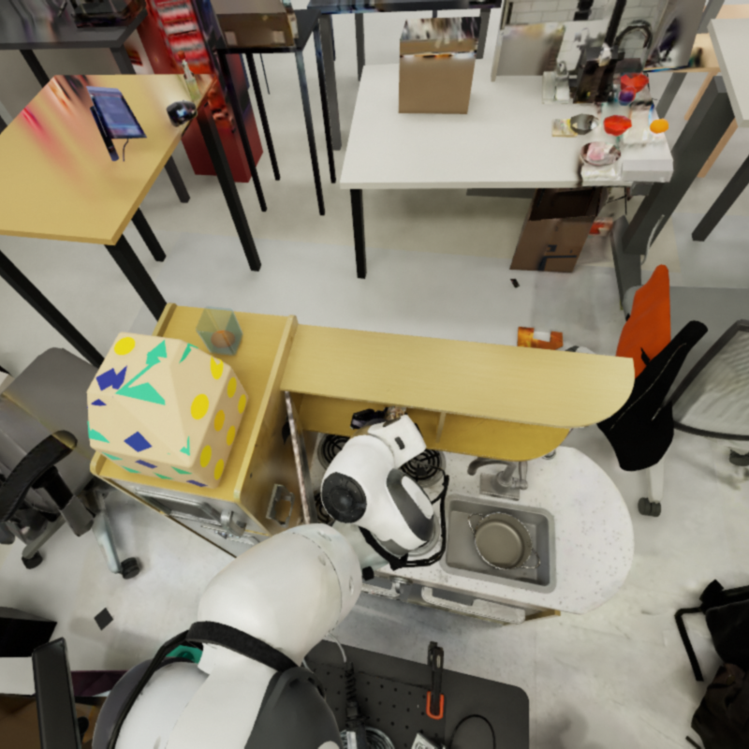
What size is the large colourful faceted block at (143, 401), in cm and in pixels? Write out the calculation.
Real span ≈ 24.0 cm
Edges: (91, 383), (236, 434)
Apparent span = √((236 − 91)² + (434 − 383)²) = 154 px
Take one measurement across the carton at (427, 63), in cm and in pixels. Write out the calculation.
Real span ≈ 28.0 cm
Edges: (399, 63), (474, 65)
Apparent span = √((474 − 399)² + (65 − 63)²) = 75 px
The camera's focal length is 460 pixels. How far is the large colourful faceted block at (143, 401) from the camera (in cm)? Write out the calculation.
Distance = focal length × real span / apparent span = 460 × 24.0 / 154 = 71.7 cm
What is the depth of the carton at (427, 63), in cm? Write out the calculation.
Distance = focal length × real span / apparent span = 460 × 28.0 / 75 = 171.7 cm
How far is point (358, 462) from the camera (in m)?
0.648
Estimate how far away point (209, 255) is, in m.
2.527
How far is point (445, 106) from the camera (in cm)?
189.9
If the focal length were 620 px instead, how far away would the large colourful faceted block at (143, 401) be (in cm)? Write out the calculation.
Distance = focal length × real span / apparent span = 620 × 24.0 / 154 = 96.6 cm
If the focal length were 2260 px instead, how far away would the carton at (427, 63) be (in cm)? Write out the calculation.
Distance = focal length × real span / apparent span = 2260 × 28.0 / 75 = 843.7 cm
